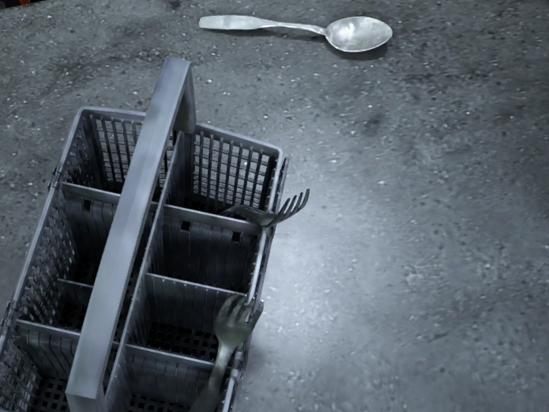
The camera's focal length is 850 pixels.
(1) How far is the spot at (543, 276) from me, looking through this camera in m?
Solution: roughly 0.702 meters
(2) Tell me the distance from the viewpoint to the dark gray basket near (179, 376). [m]
Solution: roughly 0.557 meters
(3) Compare the depth of the fork near (239, 332) and the spot at (467, 342); which is closer to the camera?
Solution: the fork near (239, 332)
(4) So how far away from us is the silver spoon near (379, 33) in this picture in m?
Solution: roughly 0.772 meters
(5) Distance to the spot at (426, 84) exceeds distance to the spot at (366, 368) by how much in m?
Solution: roughly 0.112 meters
(6) Does the spot at (498, 123) appear deeper in the image than the spot at (329, 403)? (yes/no)
Solution: yes
